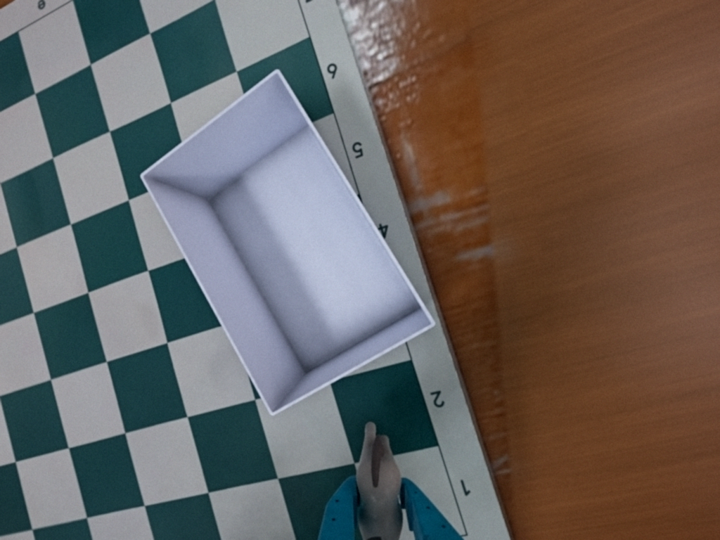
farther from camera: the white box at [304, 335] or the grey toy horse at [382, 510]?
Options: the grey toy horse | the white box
the white box
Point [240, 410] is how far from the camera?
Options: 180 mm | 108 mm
180 mm
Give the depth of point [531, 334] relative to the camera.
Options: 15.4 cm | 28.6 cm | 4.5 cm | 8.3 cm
15.4 cm
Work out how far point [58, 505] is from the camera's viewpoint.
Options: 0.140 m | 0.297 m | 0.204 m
0.204 m
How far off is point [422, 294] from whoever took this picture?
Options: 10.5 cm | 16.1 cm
16.1 cm
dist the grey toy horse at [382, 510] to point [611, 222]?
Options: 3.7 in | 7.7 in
7.7 in
